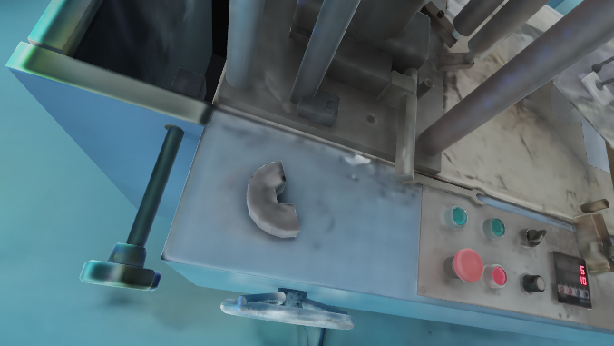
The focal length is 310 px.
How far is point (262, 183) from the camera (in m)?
0.293
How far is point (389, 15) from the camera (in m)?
0.324
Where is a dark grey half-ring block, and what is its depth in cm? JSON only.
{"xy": [278, 221], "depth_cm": 28.8}
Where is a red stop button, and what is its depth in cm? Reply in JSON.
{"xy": [471, 261], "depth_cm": 35.8}
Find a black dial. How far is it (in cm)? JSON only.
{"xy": [526, 282], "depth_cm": 41.8}
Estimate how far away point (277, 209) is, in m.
0.291
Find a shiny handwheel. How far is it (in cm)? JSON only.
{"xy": [272, 308], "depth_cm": 34.3}
